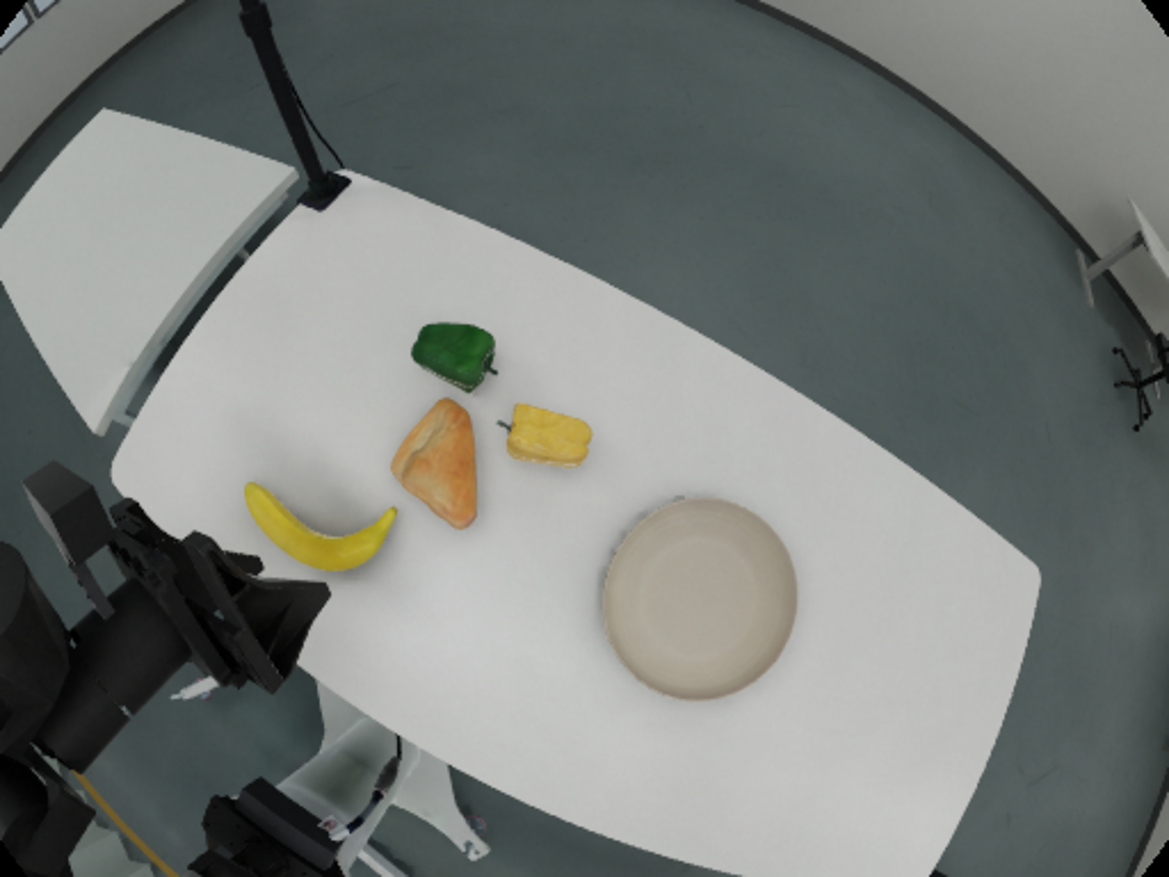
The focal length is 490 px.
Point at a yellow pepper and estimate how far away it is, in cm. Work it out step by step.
Position in the image: (569, 448)
Edges: (495, 424), (588, 450)
Apparent span = √((588 − 495)² + (450 − 424)²) = 97 px
Actual span ≈ 10.0 cm
Distance from the camera = focal length × actual span / apparent span = 490 × 10.0 / 97 = 50.5 cm
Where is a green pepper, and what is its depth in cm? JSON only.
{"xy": [469, 361], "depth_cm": 49.9}
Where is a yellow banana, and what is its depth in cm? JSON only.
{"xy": [272, 526], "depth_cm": 45.4}
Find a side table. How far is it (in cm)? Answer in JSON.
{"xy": [94, 284], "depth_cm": 59.6}
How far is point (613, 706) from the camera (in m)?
0.472
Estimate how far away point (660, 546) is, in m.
0.523
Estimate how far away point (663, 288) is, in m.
1.579
